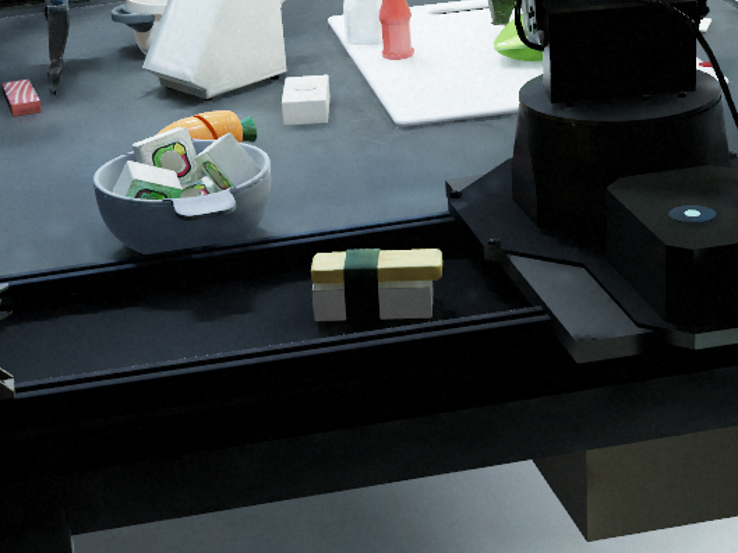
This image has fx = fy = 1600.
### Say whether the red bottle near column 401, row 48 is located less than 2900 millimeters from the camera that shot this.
yes

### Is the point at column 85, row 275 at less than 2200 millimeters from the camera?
yes

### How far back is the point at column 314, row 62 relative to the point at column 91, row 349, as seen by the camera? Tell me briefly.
By about 536 millimeters.

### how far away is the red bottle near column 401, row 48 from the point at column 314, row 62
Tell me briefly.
I get 90 millimeters.

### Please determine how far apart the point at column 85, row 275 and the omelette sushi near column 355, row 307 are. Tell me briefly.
Estimated: 179 millimeters.

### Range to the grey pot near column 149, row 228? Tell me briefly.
Its depth is about 1027 millimeters.

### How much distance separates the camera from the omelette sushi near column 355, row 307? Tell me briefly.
Roughly 960 millimeters.

